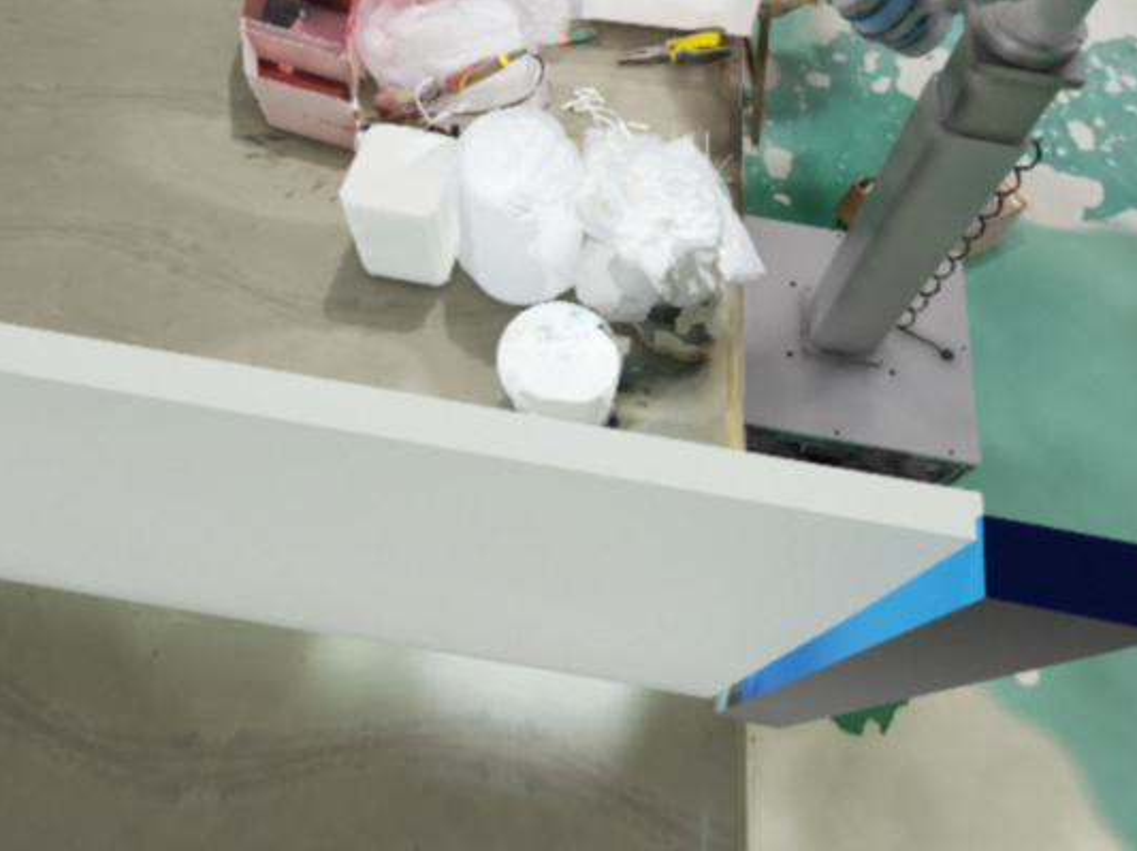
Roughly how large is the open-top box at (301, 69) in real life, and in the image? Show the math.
Physical span ≈ 13.2 cm
Endpoints: (285, 129), (311, 37)
Span in pixels = √((311 − 285)² + (129 − 37)²) = 96 px
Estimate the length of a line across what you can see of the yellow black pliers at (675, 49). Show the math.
Physical span ≈ 16.1 cm
Endpoints: (634, 49), (731, 49)
Span in pixels = 731 − 634 = 97 px
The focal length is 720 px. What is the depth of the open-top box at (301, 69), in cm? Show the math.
Depth = focal length × physical span / span in pixels = 720 × 13.2 / 96 = 99.0 cm
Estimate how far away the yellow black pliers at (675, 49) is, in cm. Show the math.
Depth = focal length × physical span / span in pixels = 720 × 16.1 / 97 = 119.5 cm
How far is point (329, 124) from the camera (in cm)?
100.8
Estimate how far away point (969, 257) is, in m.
2.094
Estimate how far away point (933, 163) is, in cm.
107.0
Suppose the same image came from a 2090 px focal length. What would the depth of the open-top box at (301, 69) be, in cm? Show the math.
Depth = focal length × physical span / span in pixels = 2090 × 13.2 / 96 = 287.4 cm
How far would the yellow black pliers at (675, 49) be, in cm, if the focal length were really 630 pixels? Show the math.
Depth = focal length × physical span / span in pixels = 630 × 16.1 / 97 = 104.6 cm
